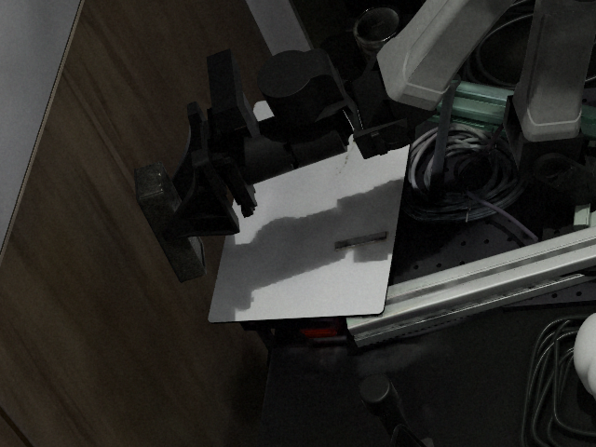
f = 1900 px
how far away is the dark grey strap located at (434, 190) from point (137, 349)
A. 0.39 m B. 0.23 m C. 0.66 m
C
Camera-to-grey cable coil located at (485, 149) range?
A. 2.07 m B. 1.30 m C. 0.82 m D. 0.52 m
A
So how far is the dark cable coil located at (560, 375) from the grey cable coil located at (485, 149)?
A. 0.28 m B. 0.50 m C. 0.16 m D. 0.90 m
A
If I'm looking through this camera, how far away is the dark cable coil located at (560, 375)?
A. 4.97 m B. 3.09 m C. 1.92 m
C
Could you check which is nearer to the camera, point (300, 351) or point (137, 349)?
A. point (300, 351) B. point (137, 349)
A
